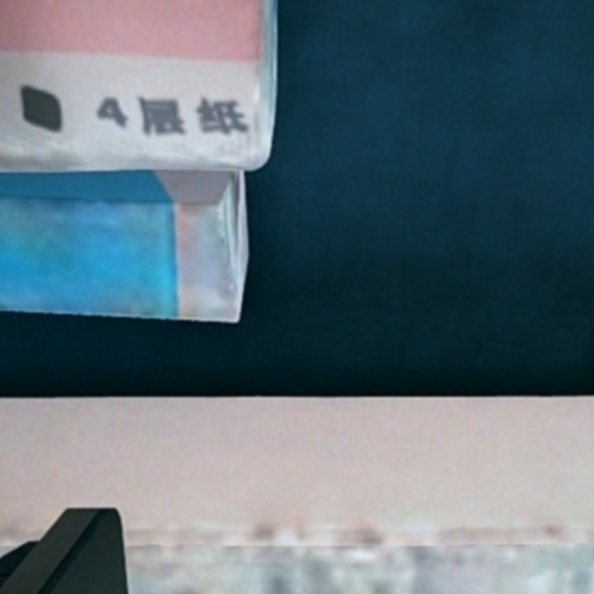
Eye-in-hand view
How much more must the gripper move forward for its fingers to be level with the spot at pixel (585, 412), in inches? 3.5
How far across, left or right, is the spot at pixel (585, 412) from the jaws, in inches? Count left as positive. -1.8
